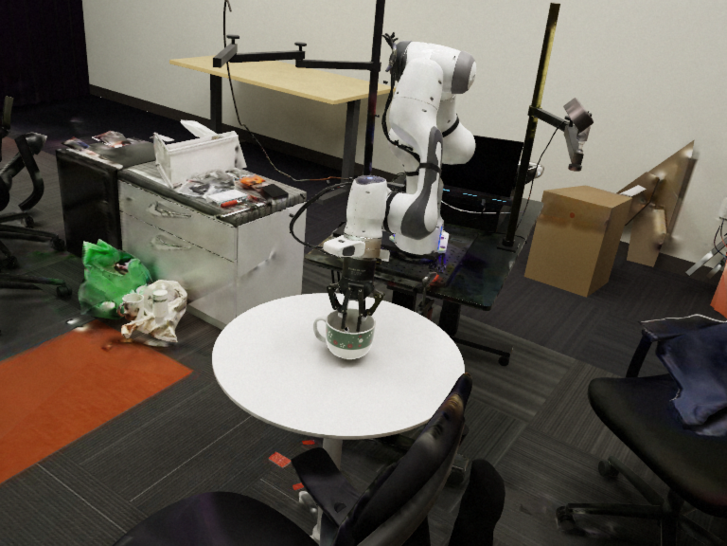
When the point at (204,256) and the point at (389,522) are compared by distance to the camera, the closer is the point at (389,522).
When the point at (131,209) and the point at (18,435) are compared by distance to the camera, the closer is the point at (18,435).
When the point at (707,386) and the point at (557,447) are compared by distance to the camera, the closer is the point at (707,386).
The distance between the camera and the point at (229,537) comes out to 1.38 metres.
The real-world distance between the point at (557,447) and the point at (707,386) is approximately 0.66 metres.
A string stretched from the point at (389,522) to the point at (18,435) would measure 1.93 metres.
